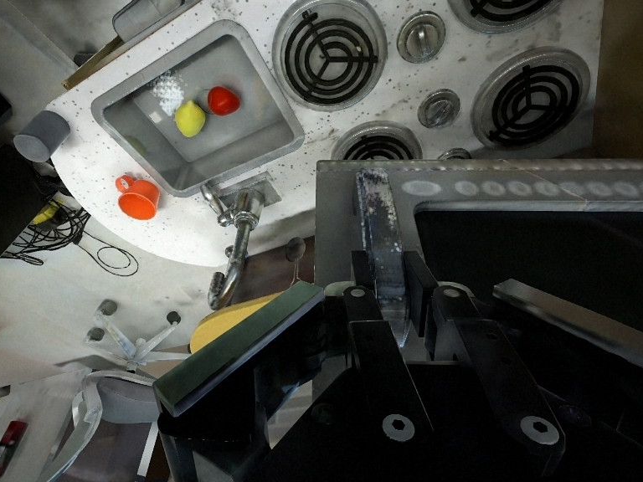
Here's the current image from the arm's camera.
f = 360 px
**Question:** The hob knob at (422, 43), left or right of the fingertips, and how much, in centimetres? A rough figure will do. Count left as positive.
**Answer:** -8

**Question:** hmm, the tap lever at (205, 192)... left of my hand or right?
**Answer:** left

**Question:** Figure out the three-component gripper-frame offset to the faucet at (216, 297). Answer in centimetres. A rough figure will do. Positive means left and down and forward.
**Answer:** 17, 18, 25

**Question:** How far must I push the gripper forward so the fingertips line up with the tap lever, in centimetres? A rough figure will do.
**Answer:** 38

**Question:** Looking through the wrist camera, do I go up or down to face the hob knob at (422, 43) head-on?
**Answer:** up

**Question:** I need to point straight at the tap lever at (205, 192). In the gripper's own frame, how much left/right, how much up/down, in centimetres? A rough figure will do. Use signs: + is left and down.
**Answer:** 21, 7

